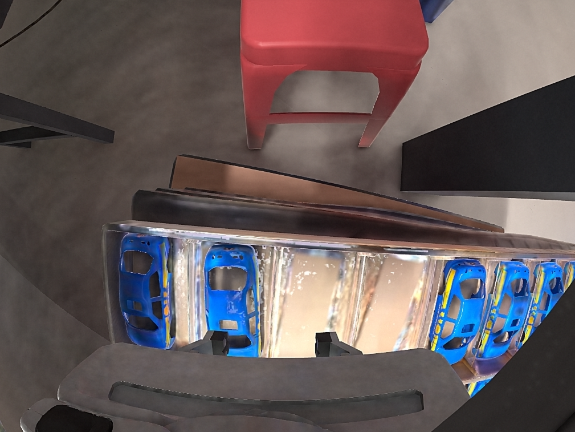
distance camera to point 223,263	23.6 cm.
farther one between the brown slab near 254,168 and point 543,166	The brown slab near 254,168.
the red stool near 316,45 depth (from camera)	29.2 cm.
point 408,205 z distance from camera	44.8 cm.
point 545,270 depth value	25.1 cm.
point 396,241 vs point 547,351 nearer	Point 547,351.
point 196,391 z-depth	10.7 cm.
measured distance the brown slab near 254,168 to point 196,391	36.8 cm.
